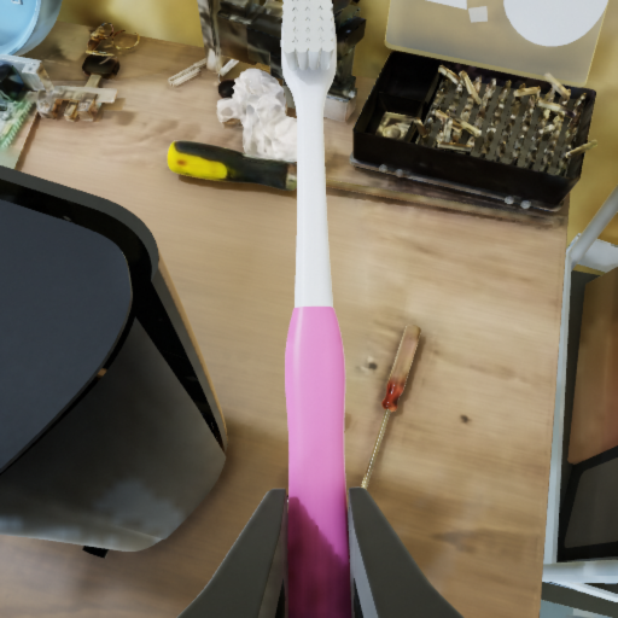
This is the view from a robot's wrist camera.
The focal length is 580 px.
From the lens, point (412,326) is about 39.8 centimetres away.
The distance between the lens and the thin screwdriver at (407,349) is 39.1 centimetres.
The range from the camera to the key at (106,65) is 50.8 centimetres.
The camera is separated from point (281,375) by 39.6 centimetres.
